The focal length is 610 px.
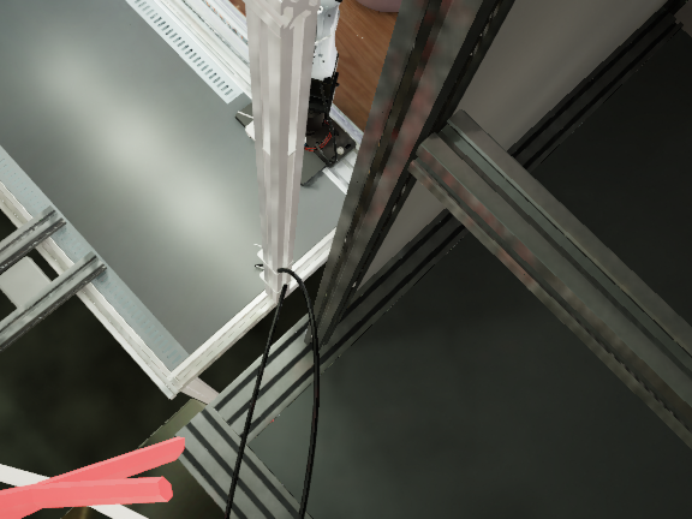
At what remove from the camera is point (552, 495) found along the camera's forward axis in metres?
0.997

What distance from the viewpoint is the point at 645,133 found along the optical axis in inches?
47.59

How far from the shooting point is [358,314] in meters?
1.044

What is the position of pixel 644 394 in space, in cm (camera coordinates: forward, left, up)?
(28.7, -14.0, -6.3)

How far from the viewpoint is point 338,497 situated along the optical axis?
3.148 feet

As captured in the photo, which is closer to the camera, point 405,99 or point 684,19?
point 405,99

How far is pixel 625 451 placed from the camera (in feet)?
3.380

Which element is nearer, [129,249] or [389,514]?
[389,514]

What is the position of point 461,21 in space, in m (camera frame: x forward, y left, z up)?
(0.208, -0.039, 0.081)

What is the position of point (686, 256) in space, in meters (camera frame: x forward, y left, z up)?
(1.144, -0.635, 0.006)

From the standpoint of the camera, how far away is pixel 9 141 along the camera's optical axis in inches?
41.70

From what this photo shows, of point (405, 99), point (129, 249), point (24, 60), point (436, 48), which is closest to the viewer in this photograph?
point (436, 48)

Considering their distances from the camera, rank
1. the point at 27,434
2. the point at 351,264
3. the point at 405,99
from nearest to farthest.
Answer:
the point at 405,99
the point at 351,264
the point at 27,434

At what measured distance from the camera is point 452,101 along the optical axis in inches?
10.96

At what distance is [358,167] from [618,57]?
1.118 meters

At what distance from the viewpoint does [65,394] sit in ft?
5.480

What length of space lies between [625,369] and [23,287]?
0.952m

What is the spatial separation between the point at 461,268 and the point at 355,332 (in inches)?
8.81

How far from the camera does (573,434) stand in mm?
1028

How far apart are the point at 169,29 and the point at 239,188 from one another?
347mm

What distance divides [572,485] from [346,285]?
0.674 meters

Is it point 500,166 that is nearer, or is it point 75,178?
point 500,166

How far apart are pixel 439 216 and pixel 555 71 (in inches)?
15.37
